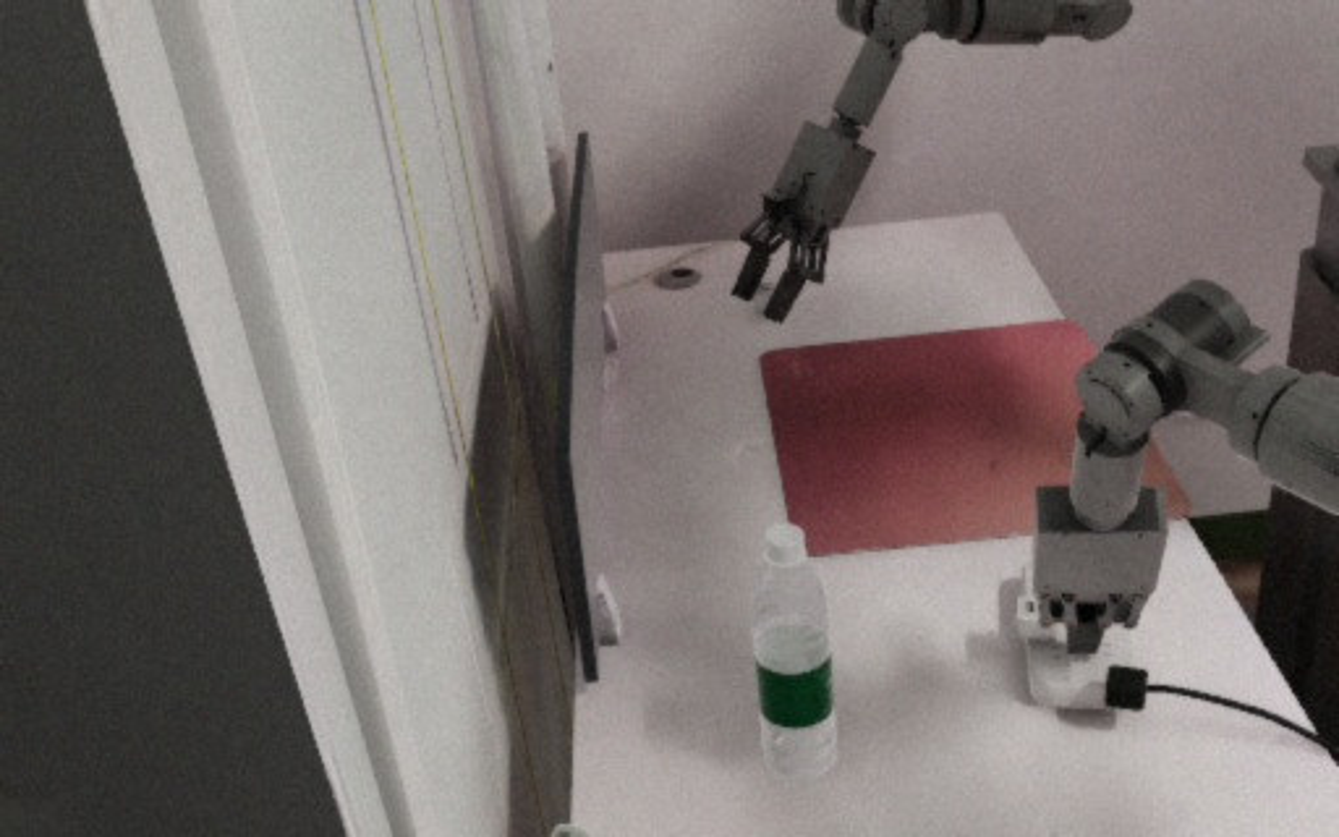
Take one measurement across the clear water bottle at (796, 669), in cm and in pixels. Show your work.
Physical span ≈ 5.8 cm
Edge pixels: (756, 673), (831, 667)
Span in pixels = √((831 - 756)² + (673 - 667)²) = 75 px
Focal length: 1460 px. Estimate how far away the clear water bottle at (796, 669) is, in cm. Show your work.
Depth = focal length · physical span / span in pixels = 1460 · 5.8 / 75 = 112.9 cm
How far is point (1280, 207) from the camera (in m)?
2.282
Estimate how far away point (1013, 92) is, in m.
2.168
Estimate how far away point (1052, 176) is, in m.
2.235
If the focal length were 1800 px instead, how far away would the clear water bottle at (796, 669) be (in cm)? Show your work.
Depth = focal length · physical span / span in pixels = 1800 · 5.8 / 75 = 139.2 cm
